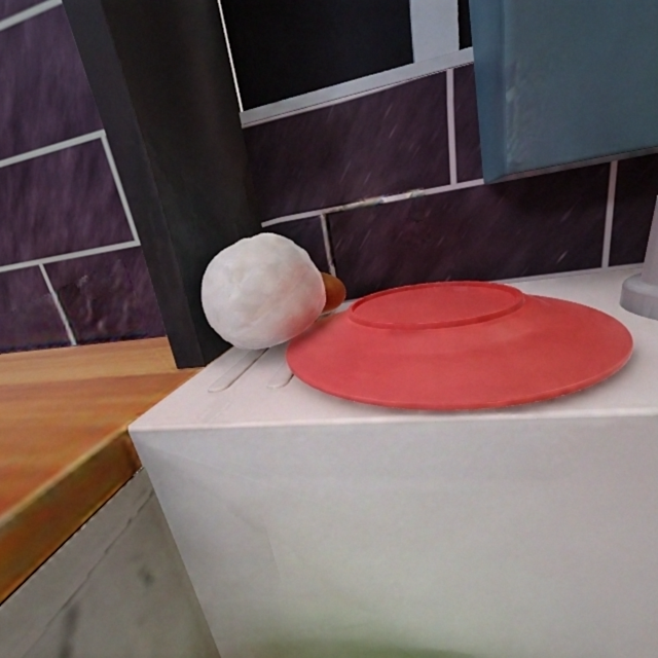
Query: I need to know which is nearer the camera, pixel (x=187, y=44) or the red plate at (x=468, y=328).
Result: the red plate at (x=468, y=328)
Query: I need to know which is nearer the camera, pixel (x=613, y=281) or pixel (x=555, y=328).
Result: pixel (x=555, y=328)
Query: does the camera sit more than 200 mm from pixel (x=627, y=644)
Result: no
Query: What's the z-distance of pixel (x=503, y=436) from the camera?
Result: 60 mm
